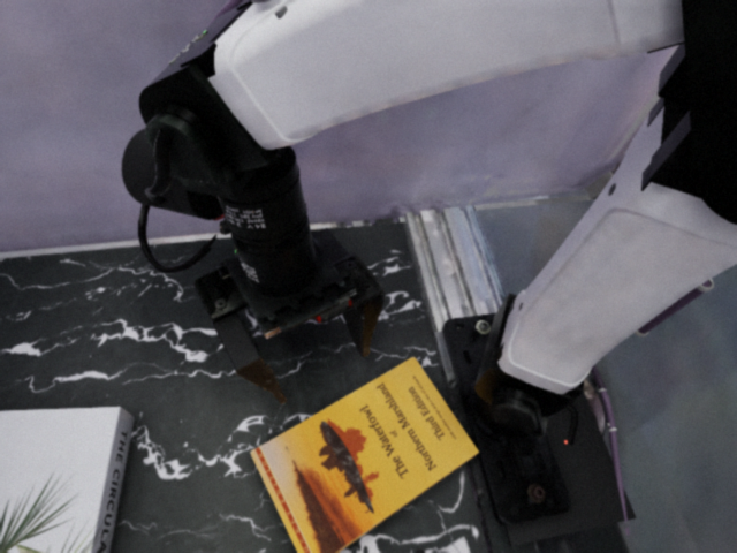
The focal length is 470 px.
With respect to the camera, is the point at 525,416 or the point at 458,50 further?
the point at 525,416

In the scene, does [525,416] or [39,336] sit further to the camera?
[39,336]

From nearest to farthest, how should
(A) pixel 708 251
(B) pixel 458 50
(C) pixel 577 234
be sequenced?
(B) pixel 458 50 < (A) pixel 708 251 < (C) pixel 577 234

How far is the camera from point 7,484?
0.365m

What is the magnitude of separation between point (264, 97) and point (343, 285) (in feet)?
0.595

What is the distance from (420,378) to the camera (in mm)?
456

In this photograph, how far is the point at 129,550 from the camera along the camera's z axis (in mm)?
382

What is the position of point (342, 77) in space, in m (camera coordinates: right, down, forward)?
(-0.011, -0.082, 0.193)

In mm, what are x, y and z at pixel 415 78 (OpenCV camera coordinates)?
(18, -76, 182)

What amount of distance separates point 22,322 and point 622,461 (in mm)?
608

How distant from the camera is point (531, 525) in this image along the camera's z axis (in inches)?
16.47

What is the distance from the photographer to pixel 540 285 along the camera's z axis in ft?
0.935

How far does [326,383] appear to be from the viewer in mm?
468

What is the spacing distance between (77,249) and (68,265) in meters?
0.030

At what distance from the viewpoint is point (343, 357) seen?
1.584 ft

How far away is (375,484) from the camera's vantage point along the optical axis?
0.406 meters

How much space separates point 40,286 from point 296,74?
0.441 metres

